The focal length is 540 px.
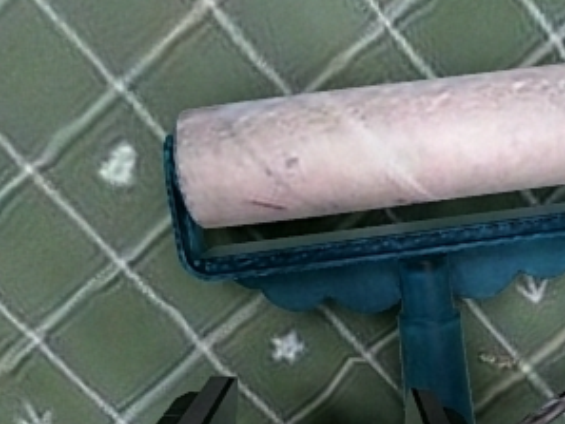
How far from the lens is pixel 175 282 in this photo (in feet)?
0.757

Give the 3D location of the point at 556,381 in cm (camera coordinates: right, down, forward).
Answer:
(12.1, 7.5, 21.5)

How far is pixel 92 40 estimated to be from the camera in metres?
0.230

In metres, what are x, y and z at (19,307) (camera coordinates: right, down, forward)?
(-0.105, 0.040, 0.238)

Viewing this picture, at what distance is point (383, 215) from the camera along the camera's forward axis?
8.63 inches

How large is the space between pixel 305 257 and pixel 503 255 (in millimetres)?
76

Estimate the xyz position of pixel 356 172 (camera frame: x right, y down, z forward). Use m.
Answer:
(0.025, -0.013, 0.178)

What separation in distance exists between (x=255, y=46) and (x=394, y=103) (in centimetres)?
7.0

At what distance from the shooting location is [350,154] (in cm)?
17.7

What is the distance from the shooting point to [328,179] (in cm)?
18.0

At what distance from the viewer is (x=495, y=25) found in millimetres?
211

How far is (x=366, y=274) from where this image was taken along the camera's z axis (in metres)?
0.202

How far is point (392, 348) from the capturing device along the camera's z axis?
0.223 m

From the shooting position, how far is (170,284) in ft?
0.758
